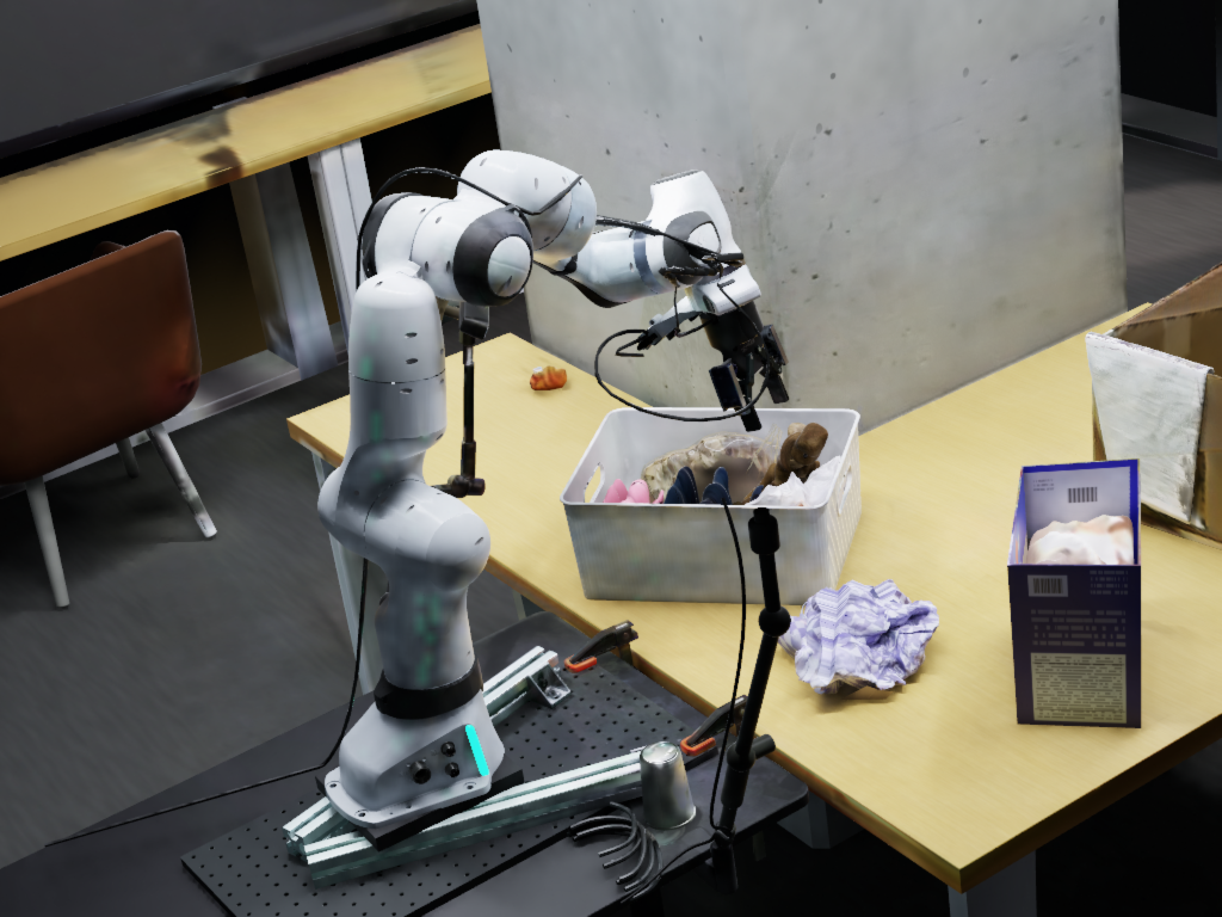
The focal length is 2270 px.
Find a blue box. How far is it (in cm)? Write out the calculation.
Pixel: (1072, 650)
Edges: (1074, 462), (1074, 725)
Size in pixels = 725 − 462 = 263 px
Physical size ≈ 34.5 cm
Distance = focal length × physical size / size in pixels = 2270 × 34.5 / 263 = 297.8 cm
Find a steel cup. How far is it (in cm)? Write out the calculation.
Pixel: (664, 808)
Edges: (664, 741), (670, 829)
Size in pixels = √((670 − 664)² + (829 − 741)²) = 88 px
Physical size ≈ 10.6 cm
Distance = focal length × physical size / size in pixels = 2270 × 10.6 / 88 = 273.4 cm
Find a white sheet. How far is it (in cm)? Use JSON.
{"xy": [1148, 414], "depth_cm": 310.7}
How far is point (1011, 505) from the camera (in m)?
3.31
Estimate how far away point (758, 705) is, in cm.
243.6
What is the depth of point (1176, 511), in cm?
313.5
